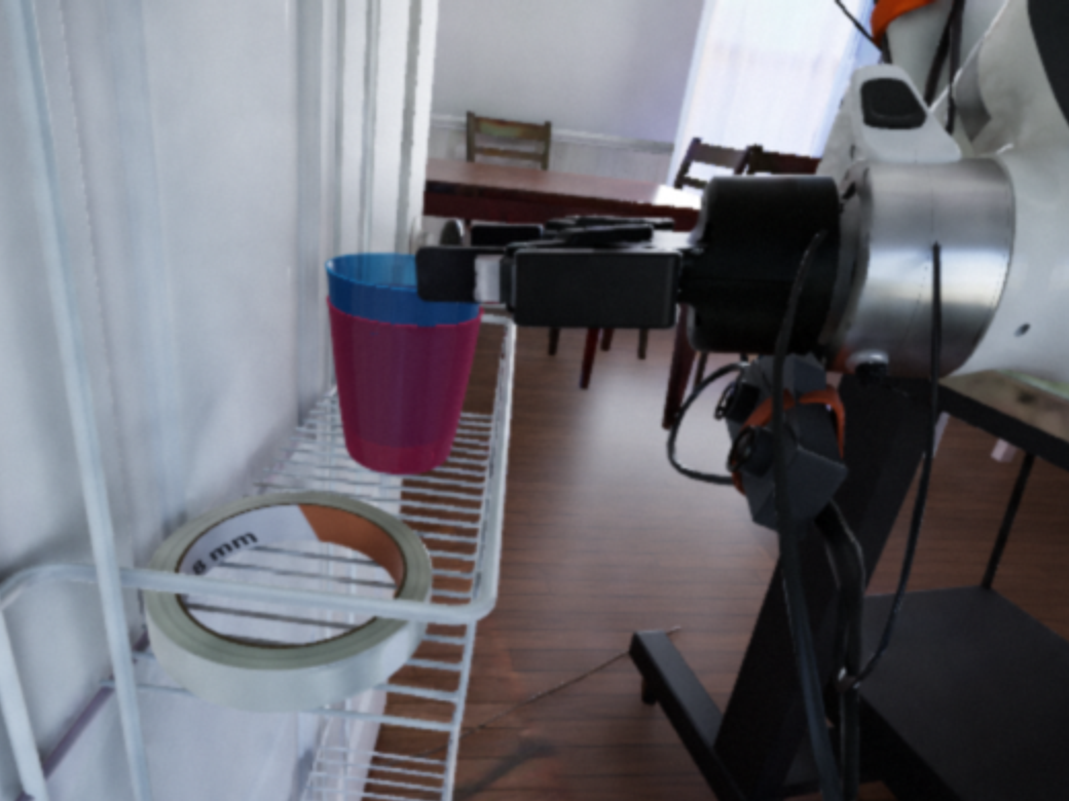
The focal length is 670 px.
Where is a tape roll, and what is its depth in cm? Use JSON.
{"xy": [356, 654], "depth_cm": 21.2}
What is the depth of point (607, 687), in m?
1.28
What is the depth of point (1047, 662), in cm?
114.0
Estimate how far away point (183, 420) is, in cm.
26.3
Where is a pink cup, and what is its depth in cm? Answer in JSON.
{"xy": [414, 397], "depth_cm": 32.0}
